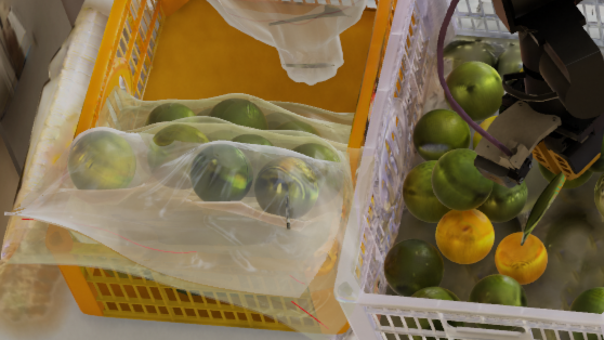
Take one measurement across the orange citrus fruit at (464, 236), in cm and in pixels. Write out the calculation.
Actual size ≈ 5.8 cm
Edges: (436, 238), (494, 235)
Size in the image = √((494 - 436)² + (238 - 235)²) = 58 px
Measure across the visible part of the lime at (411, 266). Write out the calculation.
Actual size ≈ 6.0 cm
Edges: (384, 276), (441, 256)
Size in the image = √((441 - 384)² + (276 - 256)²) = 60 px
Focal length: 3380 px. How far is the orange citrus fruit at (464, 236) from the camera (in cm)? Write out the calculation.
Distance = focal length · actual size / size in the image = 3380 · 5.8 / 58 = 338.0 cm
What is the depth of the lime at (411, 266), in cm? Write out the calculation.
Distance = focal length · actual size / size in the image = 3380 · 6.0 / 60 = 338.0 cm
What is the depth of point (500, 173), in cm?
318.2
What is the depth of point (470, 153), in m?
3.32
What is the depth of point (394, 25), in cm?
339.0
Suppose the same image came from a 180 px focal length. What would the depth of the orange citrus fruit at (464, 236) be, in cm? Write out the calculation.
Distance = focal length · actual size / size in the image = 180 · 5.8 / 58 = 18.0 cm
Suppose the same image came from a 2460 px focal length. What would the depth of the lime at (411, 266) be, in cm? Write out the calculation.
Distance = focal length · actual size / size in the image = 2460 · 6.0 / 60 = 246.0 cm
